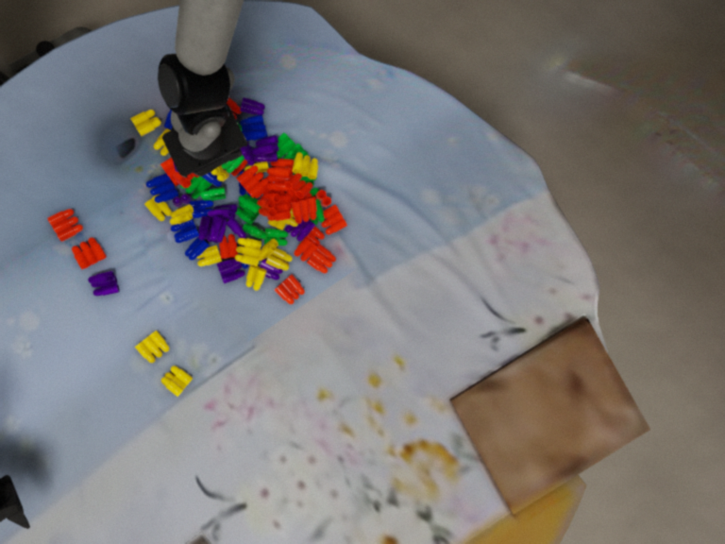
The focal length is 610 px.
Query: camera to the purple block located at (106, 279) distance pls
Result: About 96cm.
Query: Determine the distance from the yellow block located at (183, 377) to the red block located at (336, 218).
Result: It's about 37cm.
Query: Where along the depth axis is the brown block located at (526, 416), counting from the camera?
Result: The brown block located at (526, 416) sits about 111cm away.
